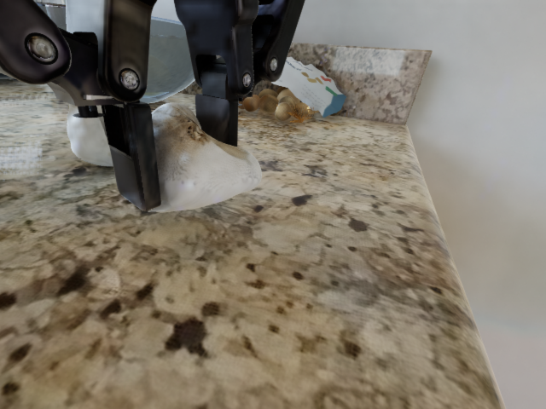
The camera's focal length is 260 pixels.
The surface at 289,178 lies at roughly 18.3 centimetres from the camera.
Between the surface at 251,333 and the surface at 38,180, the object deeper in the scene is the surface at 38,180.
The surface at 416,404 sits 6.5 centimetres from the camera.
